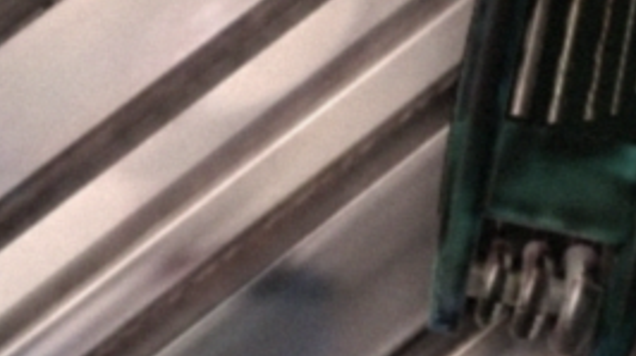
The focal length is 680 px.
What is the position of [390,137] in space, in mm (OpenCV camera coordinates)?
(18, -10, 163)

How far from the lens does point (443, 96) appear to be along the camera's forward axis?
0.530 ft

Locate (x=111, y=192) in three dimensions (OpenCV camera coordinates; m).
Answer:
(-0.045, 0.003, 0.160)

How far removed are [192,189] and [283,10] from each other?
50mm

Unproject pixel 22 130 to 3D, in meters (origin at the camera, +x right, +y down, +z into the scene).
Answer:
(-0.066, -0.011, 0.166)

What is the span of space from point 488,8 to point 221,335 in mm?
88

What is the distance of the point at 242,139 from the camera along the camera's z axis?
0.157 meters

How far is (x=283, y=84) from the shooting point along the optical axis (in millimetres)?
156

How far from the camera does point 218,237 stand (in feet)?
0.505

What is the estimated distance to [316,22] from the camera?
157 millimetres

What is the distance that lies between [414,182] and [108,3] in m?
0.083

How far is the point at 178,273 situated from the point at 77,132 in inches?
1.58

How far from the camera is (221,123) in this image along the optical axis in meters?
0.158

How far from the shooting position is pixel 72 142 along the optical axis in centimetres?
16.3

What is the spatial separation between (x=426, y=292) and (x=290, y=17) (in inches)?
2.98

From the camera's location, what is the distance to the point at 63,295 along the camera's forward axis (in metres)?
0.162

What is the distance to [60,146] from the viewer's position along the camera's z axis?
16.3cm

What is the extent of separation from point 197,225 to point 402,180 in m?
0.046
